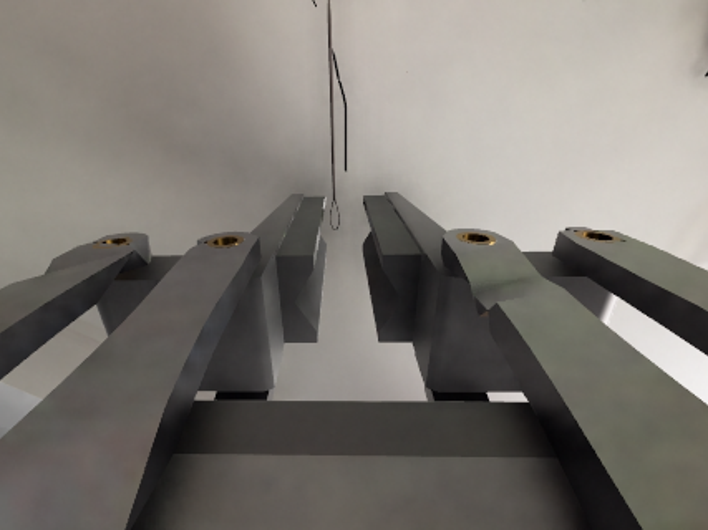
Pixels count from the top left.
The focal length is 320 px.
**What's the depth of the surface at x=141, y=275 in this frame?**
From the lens, the surface at x=141, y=275 is about 2.0 inches away.

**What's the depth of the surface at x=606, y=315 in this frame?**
From the lens, the surface at x=606, y=315 is about 2.2 inches away.

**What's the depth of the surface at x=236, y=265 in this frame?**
From the lens, the surface at x=236, y=265 is about 1.7 inches away.

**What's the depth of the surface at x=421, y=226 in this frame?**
From the lens, the surface at x=421, y=226 is about 3.0 inches away.

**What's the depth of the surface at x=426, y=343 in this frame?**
From the lens, the surface at x=426, y=343 is about 2.4 inches away.

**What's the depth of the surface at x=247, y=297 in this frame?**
From the lens, the surface at x=247, y=297 is about 2.0 inches away.

